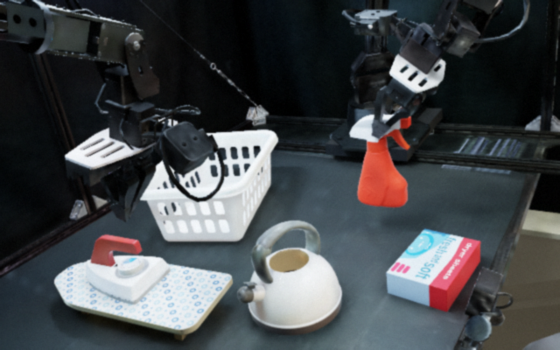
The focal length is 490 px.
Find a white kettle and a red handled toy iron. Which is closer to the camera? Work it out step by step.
White kettle: pixel (277, 305), depth ≈ 59.8 cm
Red handled toy iron: pixel (126, 275), depth ≈ 67.1 cm
Depths: 59.8 < 67.1
Closer to the camera: white kettle
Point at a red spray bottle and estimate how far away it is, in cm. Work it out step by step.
Position in the image: (376, 170)
Endpoints: (382, 152), (382, 206)
Span in pixels = 206 − 152 = 54 px
Real span ≈ 8.7 cm
Depth = focal length × real span ÷ span in pixels = 490 × 8.7 ÷ 54 = 78.9 cm
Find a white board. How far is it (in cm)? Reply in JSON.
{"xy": [167, 304], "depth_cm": 64.3}
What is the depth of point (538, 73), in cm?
103.3
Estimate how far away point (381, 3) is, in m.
0.943
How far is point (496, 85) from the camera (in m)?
1.096
